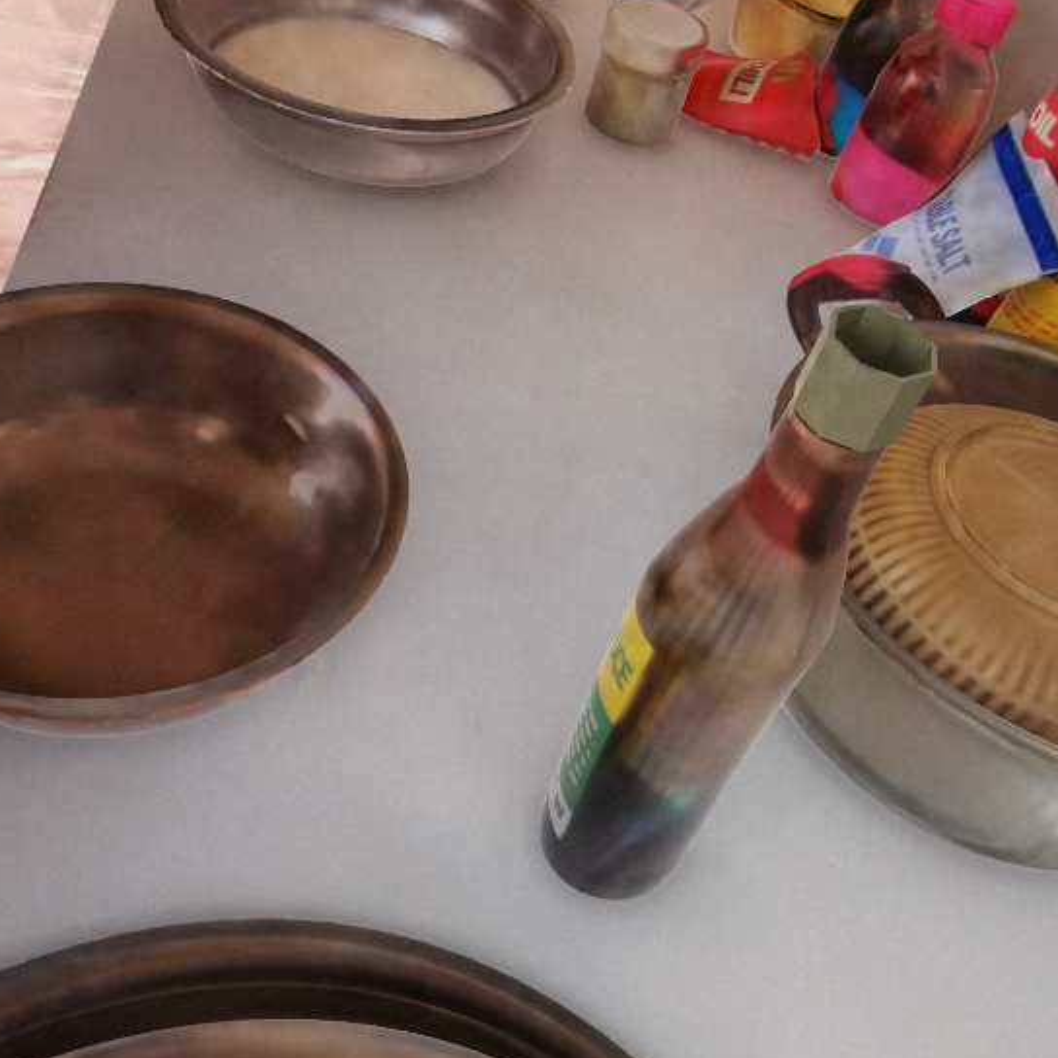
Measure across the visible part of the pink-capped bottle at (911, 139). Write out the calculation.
Actual span ≈ 13.1 cm
Edge pixels: (871, 225), (961, 37)
Span in pixels = sqrt((961 - 871)^2 + (225 - 37)^2) = 208 px
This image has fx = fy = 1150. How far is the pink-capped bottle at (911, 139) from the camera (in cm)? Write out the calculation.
Depth = focal length * actual span / span in pixels = 1150 * 13.1 / 208 = 72.4 cm
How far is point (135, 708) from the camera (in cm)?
34.2
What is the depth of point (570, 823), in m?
0.38
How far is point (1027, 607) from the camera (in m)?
0.44
